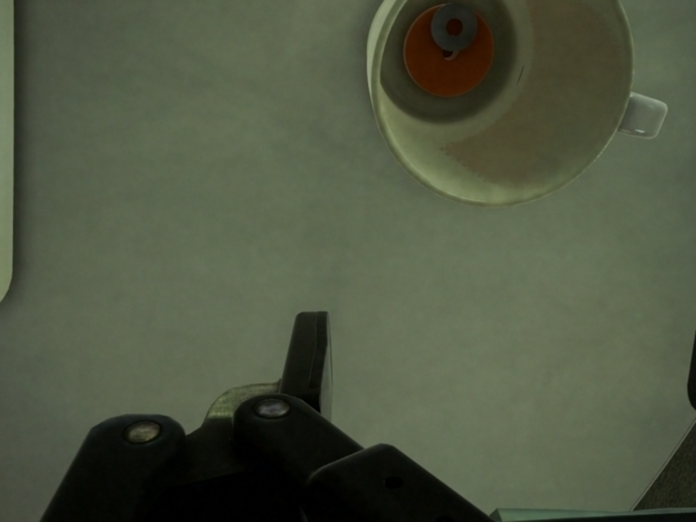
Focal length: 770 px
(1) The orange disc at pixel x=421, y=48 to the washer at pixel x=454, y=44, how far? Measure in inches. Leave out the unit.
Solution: 0.5
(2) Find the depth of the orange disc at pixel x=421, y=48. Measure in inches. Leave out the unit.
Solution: 12.5
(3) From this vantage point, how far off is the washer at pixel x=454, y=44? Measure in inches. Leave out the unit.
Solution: 12.4
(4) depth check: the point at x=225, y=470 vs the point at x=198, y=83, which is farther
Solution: point at x=198, y=83
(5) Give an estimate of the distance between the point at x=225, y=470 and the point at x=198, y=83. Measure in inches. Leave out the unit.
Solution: 9.9
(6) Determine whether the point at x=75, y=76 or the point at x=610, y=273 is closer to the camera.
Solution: point at x=75, y=76
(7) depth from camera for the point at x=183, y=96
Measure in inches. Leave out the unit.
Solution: 13.2
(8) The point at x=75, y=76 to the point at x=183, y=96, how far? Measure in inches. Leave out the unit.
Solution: 1.8
